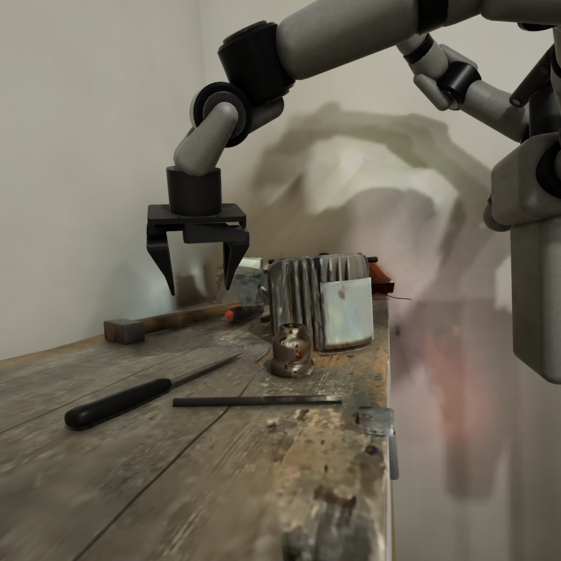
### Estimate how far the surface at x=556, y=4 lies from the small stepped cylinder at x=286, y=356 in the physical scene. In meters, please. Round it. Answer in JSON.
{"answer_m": 0.38}

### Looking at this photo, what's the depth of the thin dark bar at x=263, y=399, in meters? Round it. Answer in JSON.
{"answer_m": 0.28}

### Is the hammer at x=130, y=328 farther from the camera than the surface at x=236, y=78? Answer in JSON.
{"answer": true}

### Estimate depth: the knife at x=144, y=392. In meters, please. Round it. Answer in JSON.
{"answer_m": 0.29}

